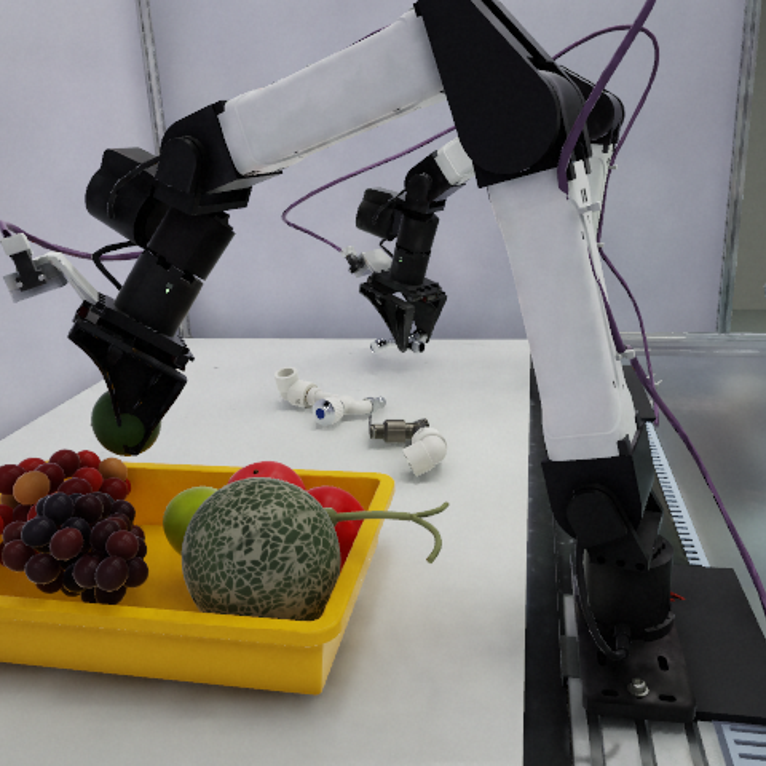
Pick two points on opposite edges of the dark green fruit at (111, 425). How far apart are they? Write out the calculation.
Real size ≈ 4.8 cm
Edge pixels: (92, 407), (134, 445)
Size in the image = √((134 - 92)² + (445 - 407)²) = 57 px
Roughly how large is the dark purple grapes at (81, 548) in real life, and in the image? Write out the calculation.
Real size ≈ 9.9 cm
Edge pixels: (3, 548), (146, 548)
Size in the image = 146 - 3 = 143 px
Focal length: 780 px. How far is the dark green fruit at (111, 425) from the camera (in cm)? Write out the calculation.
Depth = focal length × real size / size in the image = 780 × 4.8 / 57 = 65.7 cm
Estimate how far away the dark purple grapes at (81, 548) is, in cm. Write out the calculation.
Depth = focal length × real size / size in the image = 780 × 9.9 / 143 = 54.0 cm
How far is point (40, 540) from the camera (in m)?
0.554
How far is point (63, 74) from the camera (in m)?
1.187
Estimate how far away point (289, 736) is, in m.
0.500
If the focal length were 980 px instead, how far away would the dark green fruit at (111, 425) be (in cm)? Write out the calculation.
Depth = focal length × real size / size in the image = 980 × 4.8 / 57 = 82.5 cm
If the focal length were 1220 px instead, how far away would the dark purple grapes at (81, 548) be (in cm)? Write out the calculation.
Depth = focal length × real size / size in the image = 1220 × 9.9 / 143 = 84.5 cm
